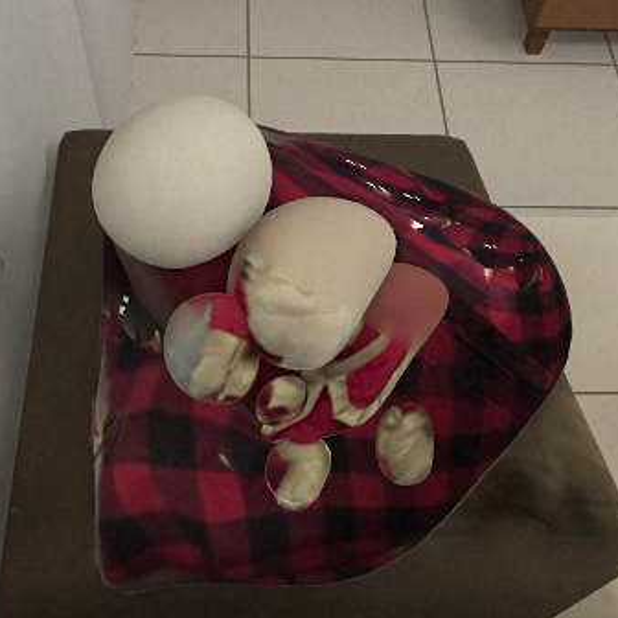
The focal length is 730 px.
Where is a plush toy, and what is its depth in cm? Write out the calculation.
Position in the image: (291, 298)
Opposite edges: (119, 127), (376, 411)
Size in the image = sqrt((376 - 119)**2 + (411 - 127)**2) = 383 px
Actual size ~ 24.9 cm
Distance = focal length * actual size / size in the image = 730 * 24.9 / 383 = 47.5 cm
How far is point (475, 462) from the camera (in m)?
0.693
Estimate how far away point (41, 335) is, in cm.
80.2
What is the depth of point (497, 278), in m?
0.749
